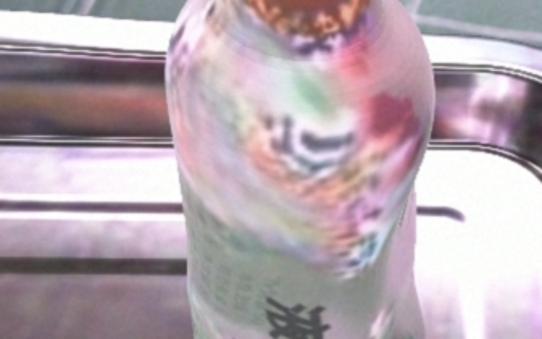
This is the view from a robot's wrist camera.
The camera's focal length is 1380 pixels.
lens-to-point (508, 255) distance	28.0 cm
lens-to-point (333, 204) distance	17.7 cm
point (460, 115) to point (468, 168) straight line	1.2 cm
